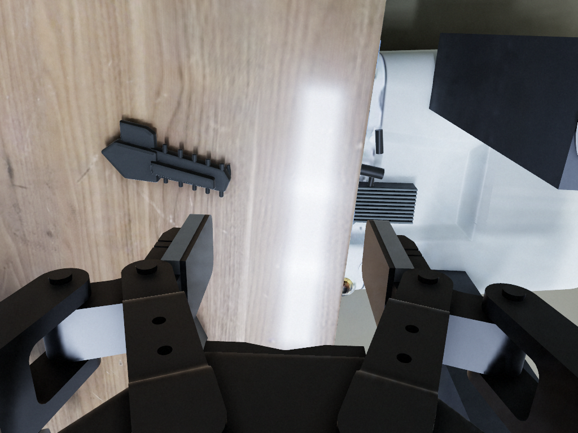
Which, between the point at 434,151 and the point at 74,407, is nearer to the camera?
the point at 74,407

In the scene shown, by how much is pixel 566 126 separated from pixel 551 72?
0.227 feet

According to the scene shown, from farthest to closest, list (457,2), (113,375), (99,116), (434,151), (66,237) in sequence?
(457,2)
(434,151)
(113,375)
(66,237)
(99,116)

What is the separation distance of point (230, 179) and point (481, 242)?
29.87 inches

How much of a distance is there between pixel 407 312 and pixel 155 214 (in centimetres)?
41.6

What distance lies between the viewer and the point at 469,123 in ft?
2.28

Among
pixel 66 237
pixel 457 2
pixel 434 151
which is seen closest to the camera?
pixel 66 237

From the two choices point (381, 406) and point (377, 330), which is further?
point (377, 330)

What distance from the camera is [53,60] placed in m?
0.42

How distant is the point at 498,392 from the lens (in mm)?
104

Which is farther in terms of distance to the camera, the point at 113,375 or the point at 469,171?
the point at 469,171

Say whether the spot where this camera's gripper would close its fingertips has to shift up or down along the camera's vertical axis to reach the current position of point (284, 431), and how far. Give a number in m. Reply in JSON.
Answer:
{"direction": "down", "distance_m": 0.022}

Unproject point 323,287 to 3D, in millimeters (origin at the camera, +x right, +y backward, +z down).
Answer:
(37, -501, 78)

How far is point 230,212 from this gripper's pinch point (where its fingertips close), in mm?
321

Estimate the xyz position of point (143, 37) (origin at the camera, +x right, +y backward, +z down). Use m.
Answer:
(-0.129, -0.408, -0.159)

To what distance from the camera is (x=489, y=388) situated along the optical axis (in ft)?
0.35

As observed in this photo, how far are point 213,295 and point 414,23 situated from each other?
98.1 cm

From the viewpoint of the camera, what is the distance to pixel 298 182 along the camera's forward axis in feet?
1.50

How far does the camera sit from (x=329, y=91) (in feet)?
1.38

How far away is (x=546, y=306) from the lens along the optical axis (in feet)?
0.34

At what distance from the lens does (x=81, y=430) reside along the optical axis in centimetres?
6.8

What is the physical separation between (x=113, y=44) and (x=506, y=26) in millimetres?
1104

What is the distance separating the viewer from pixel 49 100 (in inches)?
16.95

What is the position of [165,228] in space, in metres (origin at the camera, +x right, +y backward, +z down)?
(-0.129, -0.478, 0.013)

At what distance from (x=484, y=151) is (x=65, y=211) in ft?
2.63

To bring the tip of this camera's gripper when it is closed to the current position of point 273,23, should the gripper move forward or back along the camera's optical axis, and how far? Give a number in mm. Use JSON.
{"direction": "forward", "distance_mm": 247}

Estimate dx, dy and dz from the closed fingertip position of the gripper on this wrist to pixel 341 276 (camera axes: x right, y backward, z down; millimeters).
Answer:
(57, -341, 54)
